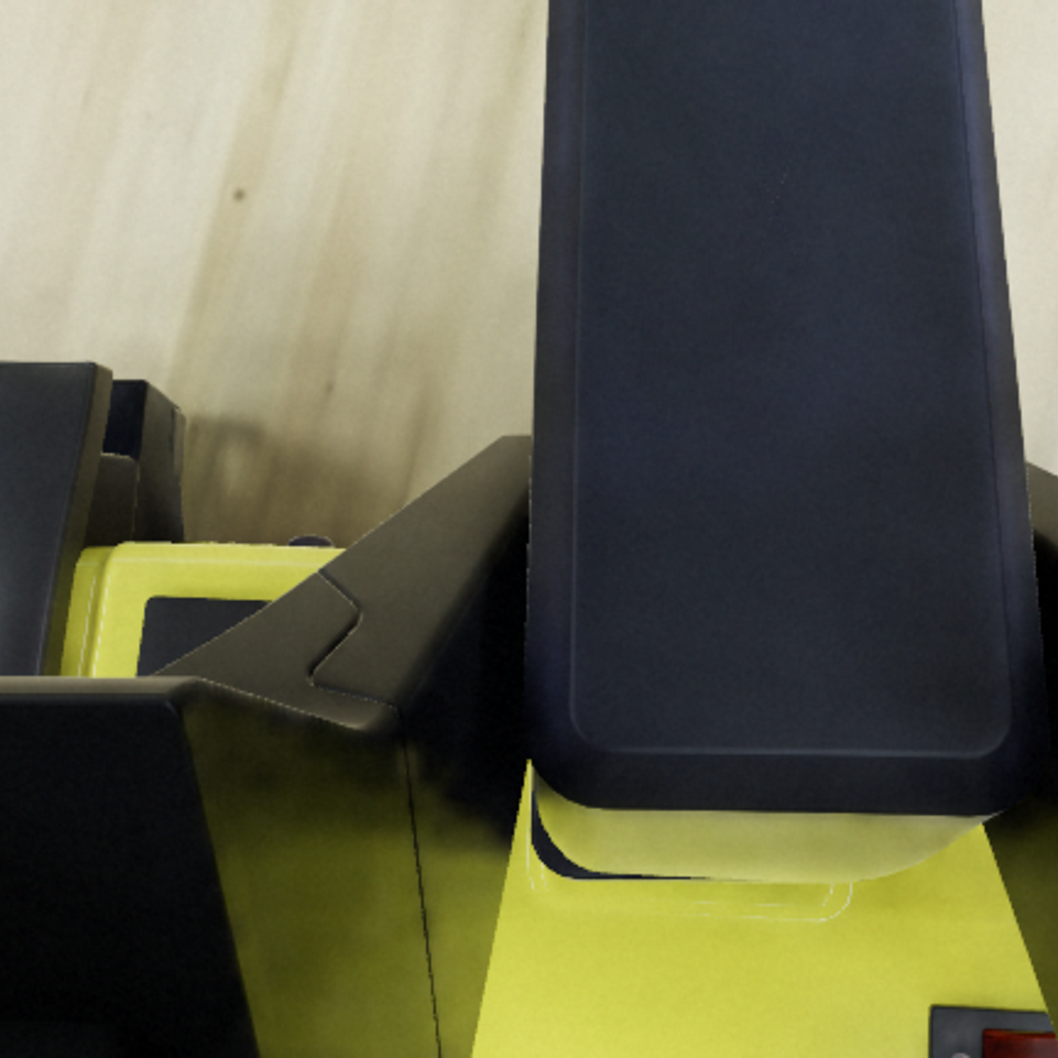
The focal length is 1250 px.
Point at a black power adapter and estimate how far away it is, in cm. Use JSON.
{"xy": [841, 255], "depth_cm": 7.8}
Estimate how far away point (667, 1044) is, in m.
0.147
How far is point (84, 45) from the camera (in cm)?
20.5
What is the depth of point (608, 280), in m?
0.078
